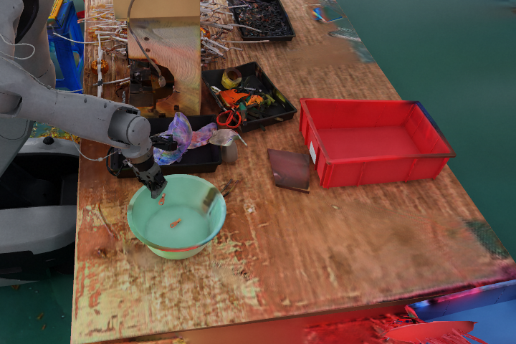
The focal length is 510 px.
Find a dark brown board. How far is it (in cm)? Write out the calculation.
Pixel: (290, 174)
Edges: (271, 168), (309, 174)
Span in pixels = √((309 − 271)² + (174 − 168)²) = 38 px
Physical span ≈ 12.3 cm
Depth = focal length × physical span / span in pixels = 510 × 12.3 / 38 = 165.1 cm
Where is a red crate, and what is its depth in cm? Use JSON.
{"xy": [340, 137], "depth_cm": 179.4}
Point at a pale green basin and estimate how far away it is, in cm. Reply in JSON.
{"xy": [200, 198], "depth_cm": 151.9}
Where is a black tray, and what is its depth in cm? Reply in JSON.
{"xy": [282, 110], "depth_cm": 190.0}
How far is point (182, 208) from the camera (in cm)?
154.5
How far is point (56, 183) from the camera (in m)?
2.30
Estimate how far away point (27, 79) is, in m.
1.13
